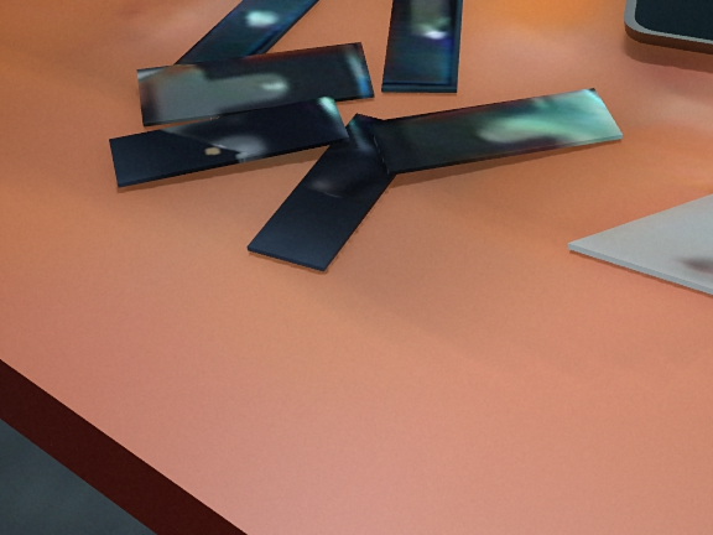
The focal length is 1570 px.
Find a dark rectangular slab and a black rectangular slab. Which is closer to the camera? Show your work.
Dark rectangular slab: pixel (422, 25), depth ≈ 45.8 cm
Black rectangular slab: pixel (428, 133), depth ≈ 41.4 cm
Depths: 41.4 < 45.8
Closer to the camera: black rectangular slab
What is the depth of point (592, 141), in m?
0.415
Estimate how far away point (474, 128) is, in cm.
41.6
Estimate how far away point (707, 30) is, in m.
0.443
